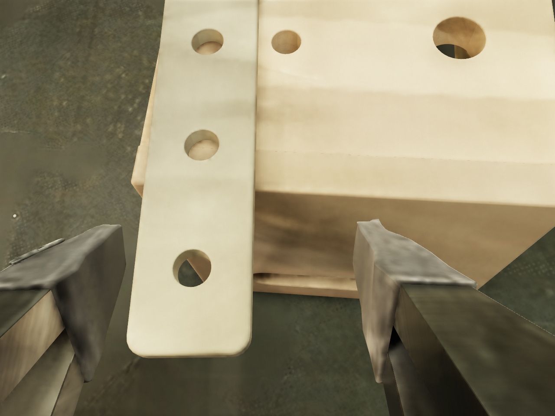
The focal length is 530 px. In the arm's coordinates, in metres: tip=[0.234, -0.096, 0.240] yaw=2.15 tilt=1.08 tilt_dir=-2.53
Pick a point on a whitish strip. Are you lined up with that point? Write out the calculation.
Whitish strip: pixel (174, 201)
Spot straight below the gripper: (279, 346)
Error right in the image ≈ -0.022 m
Error up in the image ≈ 0.019 m
Image right, in the arm's axes = (cos(yaw), sin(yaw)) = (cos(2.15), sin(2.15)) = (-0.547, 0.837)
Image up, in the arm's axes = (-sin(yaw), cos(yaw)) = (-0.837, -0.547)
Move = error right × image right + error up × image up = -0.022 × (-0.547, 0.837) + 0.019 × (-0.837, -0.547) = (-0.004, -0.029) m
New position = tip + move = (0.234, -0.096) + (-0.004, -0.029) = (0.230, -0.125) m
Distance to move = √((-0.004)² + (-0.029)²) = 0.029 m
Lined up (within 0.02 m)? 0.029 ≥ 0.02, so no
